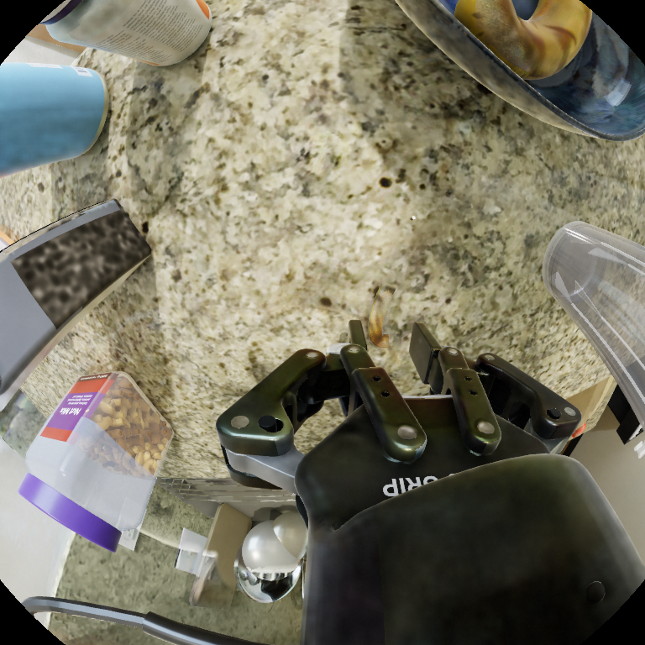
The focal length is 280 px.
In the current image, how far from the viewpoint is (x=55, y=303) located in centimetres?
9.1

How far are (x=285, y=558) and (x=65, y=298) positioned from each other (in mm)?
700

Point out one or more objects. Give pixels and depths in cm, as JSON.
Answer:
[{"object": "clear jar", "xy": [97, 445], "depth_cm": 17.4}, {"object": "black pepper mill", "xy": [43, 296], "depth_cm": 8.5}, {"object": "shiny silver container", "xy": [264, 574], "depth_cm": 46.5}]

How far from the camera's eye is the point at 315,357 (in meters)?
0.116

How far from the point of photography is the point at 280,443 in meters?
0.074

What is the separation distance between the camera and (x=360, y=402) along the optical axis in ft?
0.333

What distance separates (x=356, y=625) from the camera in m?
0.023

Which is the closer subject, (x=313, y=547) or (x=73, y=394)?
(x=313, y=547)

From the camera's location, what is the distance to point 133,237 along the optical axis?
6.05 inches

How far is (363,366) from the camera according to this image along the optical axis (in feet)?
0.359

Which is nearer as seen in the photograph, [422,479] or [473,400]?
[422,479]

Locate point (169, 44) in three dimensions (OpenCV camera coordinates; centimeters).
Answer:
(-7.6, -13.9, 7.7)

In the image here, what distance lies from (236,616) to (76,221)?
43.05 inches

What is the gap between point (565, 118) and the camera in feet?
0.202

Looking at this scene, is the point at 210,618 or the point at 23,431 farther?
the point at 210,618

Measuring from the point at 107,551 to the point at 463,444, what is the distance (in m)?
0.722

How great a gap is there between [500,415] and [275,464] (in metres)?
0.104

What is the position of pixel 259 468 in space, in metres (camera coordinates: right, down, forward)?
(-0.019, 0.043, 0.075)
